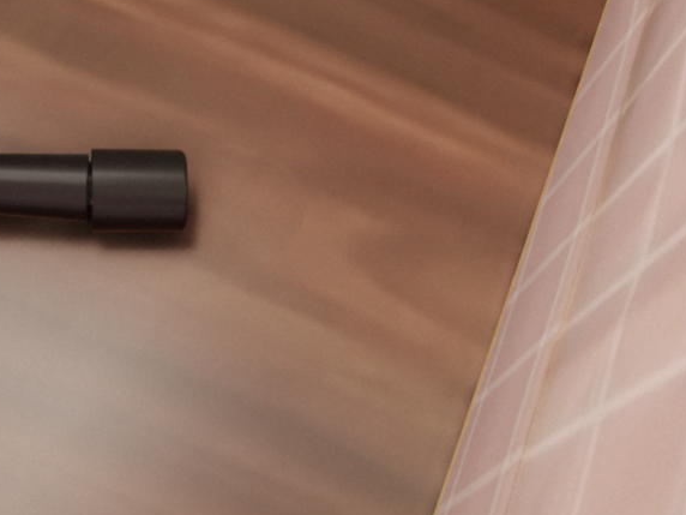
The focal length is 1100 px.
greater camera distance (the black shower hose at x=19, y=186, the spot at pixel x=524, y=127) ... the spot at pixel x=524, y=127
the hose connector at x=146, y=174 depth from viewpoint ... 28.9 centimeters
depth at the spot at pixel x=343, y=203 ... 32.4 centimeters
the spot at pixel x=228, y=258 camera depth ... 30.9 centimeters
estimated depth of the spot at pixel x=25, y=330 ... 28.9 centimeters
